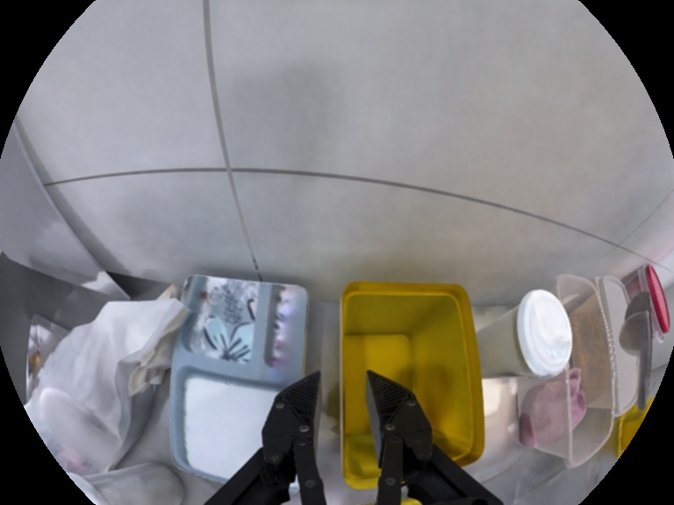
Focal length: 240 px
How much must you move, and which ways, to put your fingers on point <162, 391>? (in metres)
Left by 0.205 meters, down by 0.060 meters, forward by 0.034 meters.

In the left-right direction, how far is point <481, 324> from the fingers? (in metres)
Right by 0.198 meters.

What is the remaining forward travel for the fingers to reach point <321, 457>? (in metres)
Roughly 0.030 meters.

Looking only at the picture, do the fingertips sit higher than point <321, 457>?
Yes.

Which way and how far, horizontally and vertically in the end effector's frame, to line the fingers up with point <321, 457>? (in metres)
Left by 0.021 meters, down by 0.114 meters.

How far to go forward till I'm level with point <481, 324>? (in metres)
Roughly 0.127 meters.

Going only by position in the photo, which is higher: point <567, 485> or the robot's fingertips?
The robot's fingertips.

